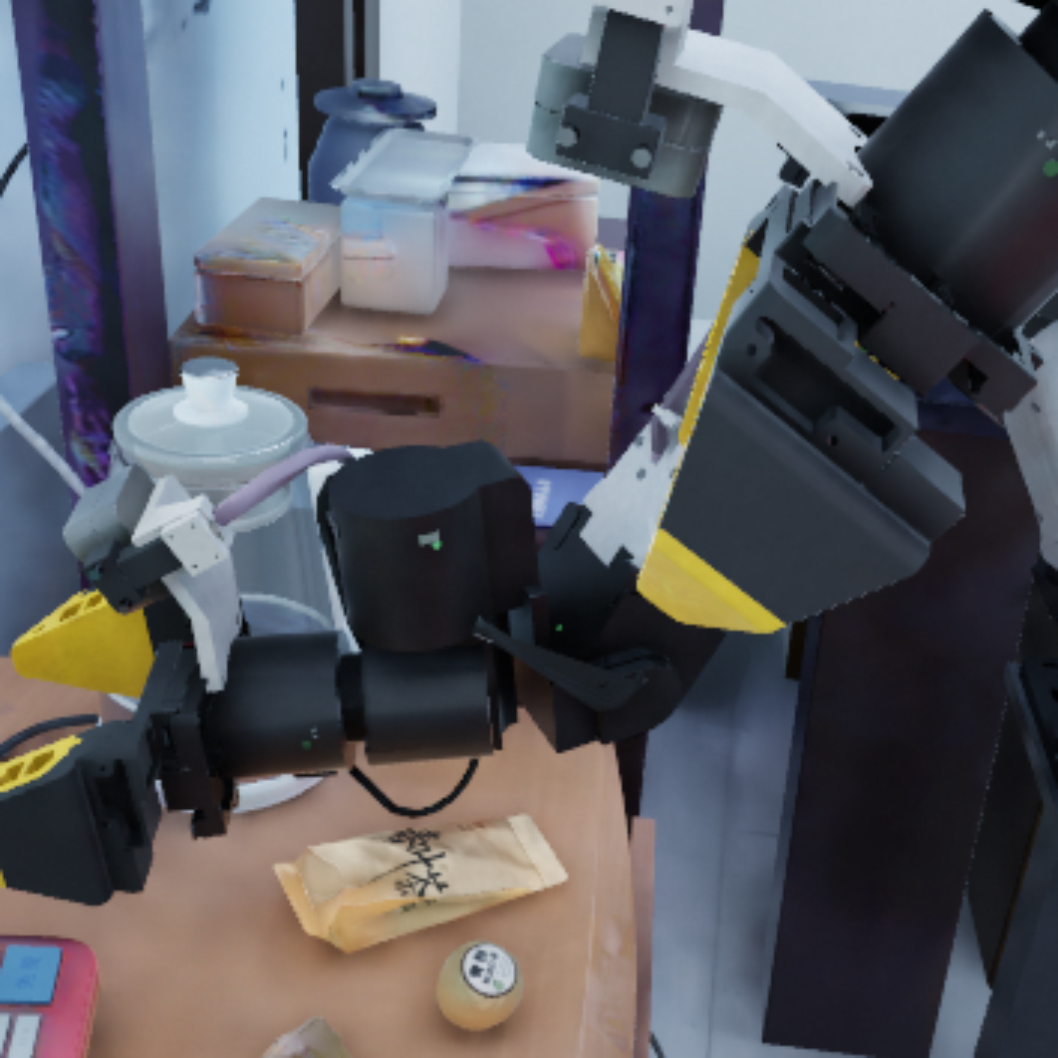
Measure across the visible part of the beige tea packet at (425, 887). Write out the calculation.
Actual span ~ 4.9 cm
Opposite edges: (406, 828), (437, 923)
Span in pixels = sqrt((437 - 406)**2 + (923 - 828)**2) = 100 px
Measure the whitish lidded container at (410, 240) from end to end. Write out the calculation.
Actual span ~ 6.5 cm
Opposite edges: (394, 203), (394, 310)
Span in pixels = 310 - 203 = 107 px
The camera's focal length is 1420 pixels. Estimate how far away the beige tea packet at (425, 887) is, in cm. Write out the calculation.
Depth = focal length * actual span / span in pixels = 1420 * 4.9 / 100 = 69.6 cm
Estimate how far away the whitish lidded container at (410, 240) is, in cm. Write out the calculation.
Depth = focal length * actual span / span in pixels = 1420 * 6.5 / 107 = 86.3 cm
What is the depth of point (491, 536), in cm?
53.5
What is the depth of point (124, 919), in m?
0.650
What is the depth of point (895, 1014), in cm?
116.9
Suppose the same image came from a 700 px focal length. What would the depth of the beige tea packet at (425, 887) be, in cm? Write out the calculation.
Depth = focal length * actual span / span in pixels = 700 * 4.9 / 100 = 34.3 cm
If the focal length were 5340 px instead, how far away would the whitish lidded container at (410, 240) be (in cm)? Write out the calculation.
Depth = focal length * actual span / span in pixels = 5340 * 6.5 / 107 = 324.4 cm
